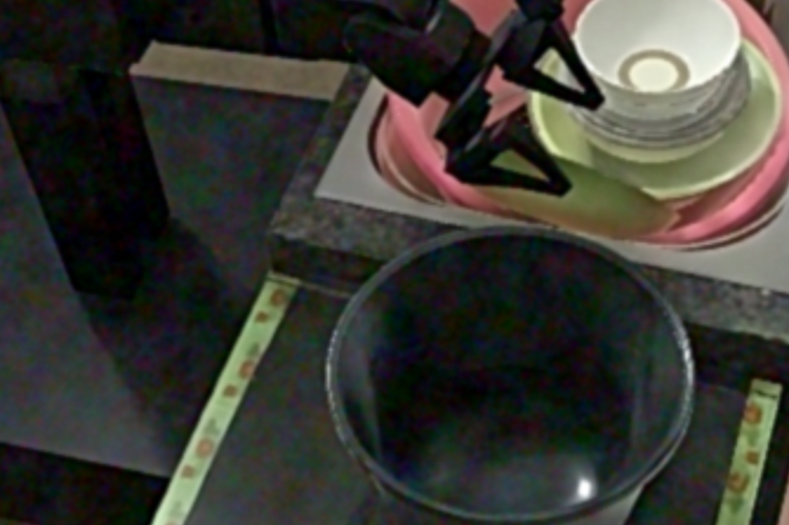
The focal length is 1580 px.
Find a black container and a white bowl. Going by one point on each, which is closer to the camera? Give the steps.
Black container: pixel (516, 467), depth: about 115.5 cm
White bowl: pixel (674, 34), depth: about 136.3 cm
Compare the depths: 115.5 < 136.3
Answer: black container
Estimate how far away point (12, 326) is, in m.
1.97
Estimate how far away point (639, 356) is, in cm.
107.0
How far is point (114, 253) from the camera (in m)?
1.89
